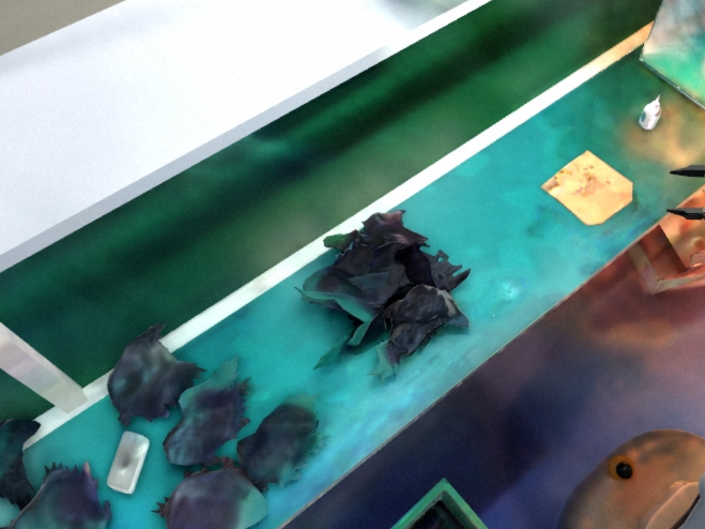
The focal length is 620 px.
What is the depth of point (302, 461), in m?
1.103
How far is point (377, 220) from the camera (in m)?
1.353
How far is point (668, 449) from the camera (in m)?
1.600
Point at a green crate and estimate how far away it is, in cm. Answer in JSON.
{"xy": [472, 524], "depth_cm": 128.4}
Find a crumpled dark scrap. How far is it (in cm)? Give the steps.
Pixel: (410, 319)
Endpoints: (390, 329), (455, 300)
Size in pixels = √((455 − 390)² + (329 − 300)²) = 71 px
True size ≈ 14.1 cm
Distance = focal length × true size ÷ size in pixels = 620 × 14.1 ÷ 71 = 123.1 cm
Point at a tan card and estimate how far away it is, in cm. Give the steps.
Pixel: (596, 192)
Endpoints: (564, 167), (618, 211)
Size in pixels = √((618 − 564)² + (211 − 167)²) = 70 px
True size ≈ 16.1 cm
Distance = focal length × true size ÷ size in pixels = 620 × 16.1 ÷ 70 = 142.6 cm
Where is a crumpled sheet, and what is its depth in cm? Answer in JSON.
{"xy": [347, 300], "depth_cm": 121.3}
